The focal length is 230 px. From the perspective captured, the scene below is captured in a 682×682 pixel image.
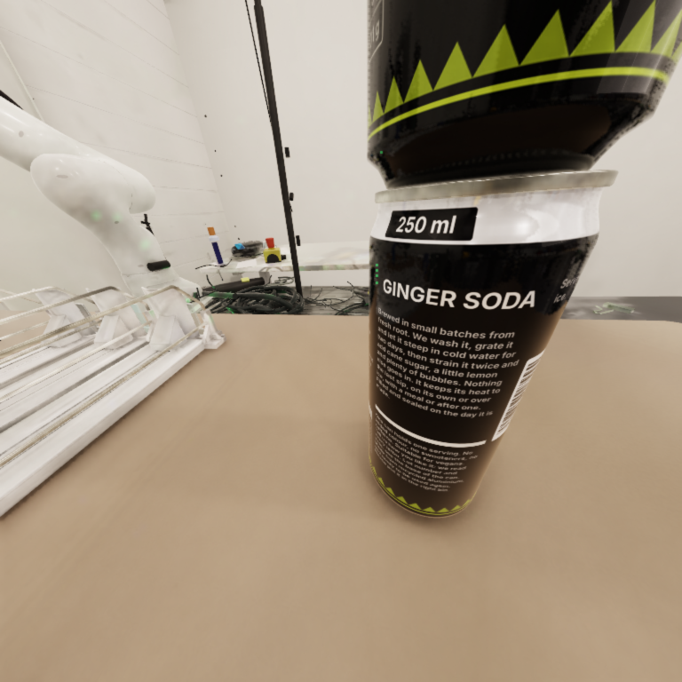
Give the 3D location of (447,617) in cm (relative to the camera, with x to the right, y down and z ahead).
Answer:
(3.9, 10.3, 8.3)

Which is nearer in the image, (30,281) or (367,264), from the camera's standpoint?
(367,264)

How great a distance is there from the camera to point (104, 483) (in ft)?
0.441

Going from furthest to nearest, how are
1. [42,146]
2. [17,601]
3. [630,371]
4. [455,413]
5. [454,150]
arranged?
1. [42,146]
2. [630,371]
3. [17,601]
4. [455,413]
5. [454,150]

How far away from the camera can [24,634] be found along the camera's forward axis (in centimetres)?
8.6

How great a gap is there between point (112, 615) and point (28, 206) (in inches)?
81.03

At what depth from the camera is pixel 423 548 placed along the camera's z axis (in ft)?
0.330

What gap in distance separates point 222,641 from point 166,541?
1.99 inches

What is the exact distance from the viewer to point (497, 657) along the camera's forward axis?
76 mm

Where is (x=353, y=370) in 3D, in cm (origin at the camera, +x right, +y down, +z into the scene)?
(1.2, 2.8, 21.1)

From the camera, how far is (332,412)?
0.170m

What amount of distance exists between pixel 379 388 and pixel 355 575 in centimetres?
8.2

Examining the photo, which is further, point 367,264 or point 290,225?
point 367,264

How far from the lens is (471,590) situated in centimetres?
8.9

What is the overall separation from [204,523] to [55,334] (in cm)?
14.3

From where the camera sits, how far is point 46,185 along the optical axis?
432 millimetres

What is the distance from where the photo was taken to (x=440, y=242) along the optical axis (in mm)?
48
